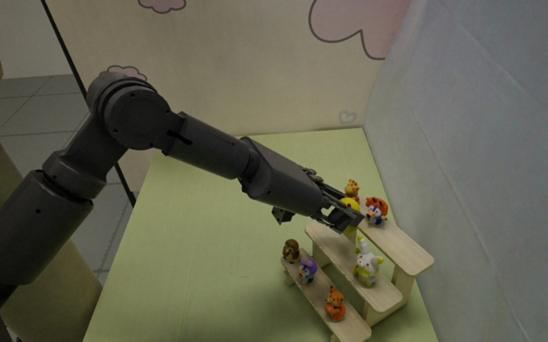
So how far away from us is the purple hooded animal figurine @ (x=308, y=273) in this picture? Round it.
Answer: Close to 0.62 m.
Tell me the distance between the camera and the orange animal figurine @ (x=337, y=307). Round it.
Answer: The depth is 0.58 m.
Which one is more distant from the lens: pixel (x=49, y=311) or pixel (x=155, y=270)?
Answer: Pixel (x=155, y=270) is more distant.
I want to know how far the purple hooded animal figurine @ (x=308, y=273) is from the brown owl figurine @ (x=293, y=249). Round it.
Answer: 0.06 m
depth of pixel (x=155, y=296)
Round it.
Answer: Roughly 0.70 m from the viewpoint.
Estimate how far from the lens the brown owl figurine @ (x=293, y=249) is. Round it.
Answer: The camera is 0.65 m from the brown owl figurine @ (x=293, y=249).
what is distance between the orange animal figurine @ (x=337, y=307) and pixel (x=273, y=212)
Round it.
Answer: My estimate is 0.20 m.
Depth to pixel (x=423, y=312), please. Round it.
Answer: Its depth is about 0.64 m.
